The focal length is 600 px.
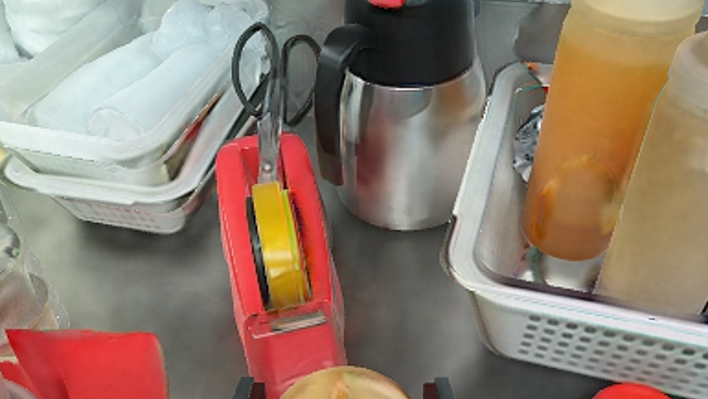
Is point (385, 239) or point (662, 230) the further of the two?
point (385, 239)

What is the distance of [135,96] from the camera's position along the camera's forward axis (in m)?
0.448

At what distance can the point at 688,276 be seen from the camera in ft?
1.076

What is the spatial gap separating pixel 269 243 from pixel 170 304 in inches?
6.04

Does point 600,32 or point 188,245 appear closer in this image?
point 600,32

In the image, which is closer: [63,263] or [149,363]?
[149,363]

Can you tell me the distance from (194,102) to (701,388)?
0.386 meters

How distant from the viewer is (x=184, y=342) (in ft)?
1.413

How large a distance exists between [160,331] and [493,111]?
0.976 ft

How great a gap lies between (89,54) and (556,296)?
1.473 feet

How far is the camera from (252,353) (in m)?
0.333

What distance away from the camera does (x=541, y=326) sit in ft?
1.170

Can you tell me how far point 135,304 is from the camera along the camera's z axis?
0.460 metres

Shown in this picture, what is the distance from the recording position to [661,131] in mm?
296

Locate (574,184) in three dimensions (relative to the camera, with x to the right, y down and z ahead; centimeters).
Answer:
(15.2, -1.0, 41.5)

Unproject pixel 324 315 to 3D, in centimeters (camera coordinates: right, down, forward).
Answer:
(-1.6, 6.5, 33.6)

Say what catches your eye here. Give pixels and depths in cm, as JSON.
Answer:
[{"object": "silver black thermal jug", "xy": [398, 46], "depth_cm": 41.2}]

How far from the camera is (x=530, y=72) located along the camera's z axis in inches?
19.84
